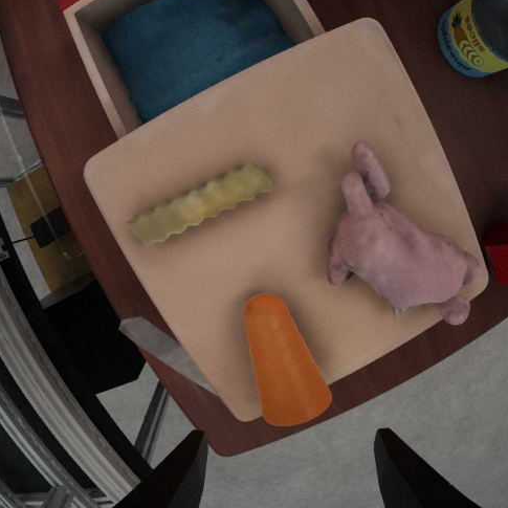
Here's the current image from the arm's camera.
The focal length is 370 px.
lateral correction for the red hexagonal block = 172 mm right.
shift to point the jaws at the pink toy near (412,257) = 45 mm right, then 53 mm up.
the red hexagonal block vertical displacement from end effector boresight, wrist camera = 24 mm up.
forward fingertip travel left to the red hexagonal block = 158 mm.
